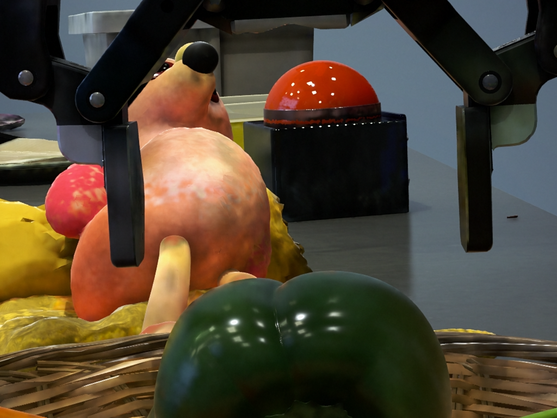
How far back is the black box at (321,133) relative to point (264,315), as seen by the camera, in mm? Number only.
Answer: 759
How far back is point (352,91) relative to point (297,390), as seen by the camera, in mm? Number only.
Answer: 775
What's the distance from my viewpoint to point (439,0), in mm? Number only.
Answer: 371
How much distance separates the camera from point (36,71), in mm? Number only.
Answer: 380
How much distance separates the camera from point (106,51), in mm? Number only.
Answer: 380
please estimate depth for point (394,4)
(Unit: mm) Number only.
Answer: 371
